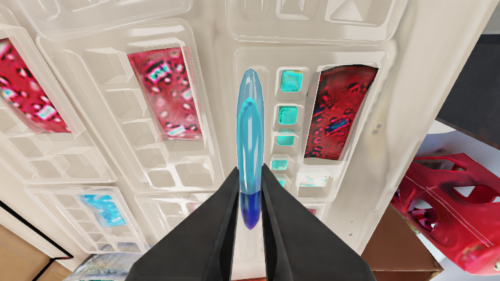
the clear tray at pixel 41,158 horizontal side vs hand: left
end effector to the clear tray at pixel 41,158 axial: 1.5 inches
